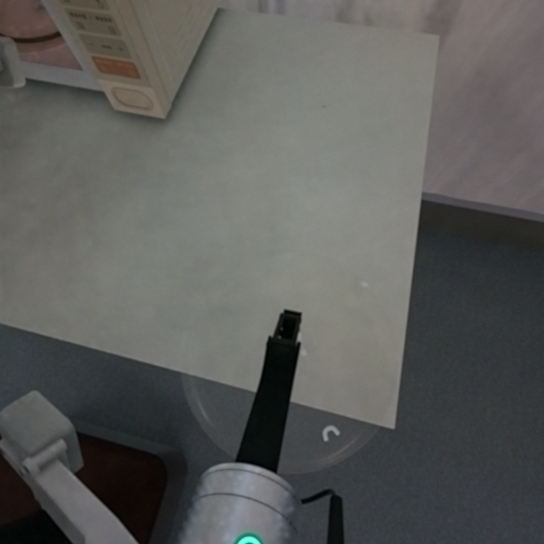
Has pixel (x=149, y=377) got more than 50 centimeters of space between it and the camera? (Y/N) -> Y
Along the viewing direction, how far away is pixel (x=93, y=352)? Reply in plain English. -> The camera is separated from pixel (x=93, y=352) by 114.2 centimeters.
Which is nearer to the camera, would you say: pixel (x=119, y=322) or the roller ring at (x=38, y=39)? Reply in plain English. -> Between the roller ring at (x=38, y=39) and pixel (x=119, y=322), the nearer to the camera turns out to be pixel (x=119, y=322).
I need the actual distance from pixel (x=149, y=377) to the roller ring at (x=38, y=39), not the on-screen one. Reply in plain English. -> The distance from pixel (x=149, y=377) to the roller ring at (x=38, y=39) is 91.5 centimeters.
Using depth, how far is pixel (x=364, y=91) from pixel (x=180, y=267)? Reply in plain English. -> A string stretched from pixel (x=364, y=91) to pixel (x=180, y=267) would measure 38.4 centimeters.
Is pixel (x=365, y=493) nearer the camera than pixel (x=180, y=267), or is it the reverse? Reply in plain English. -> Comparing how far pixel (x=365, y=493) and pixel (x=180, y=267) are from the camera, the nearer is pixel (x=180, y=267).
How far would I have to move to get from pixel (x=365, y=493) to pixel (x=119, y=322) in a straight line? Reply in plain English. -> The vector from pixel (x=365, y=493) to pixel (x=119, y=322) has a length of 92.2 centimeters.
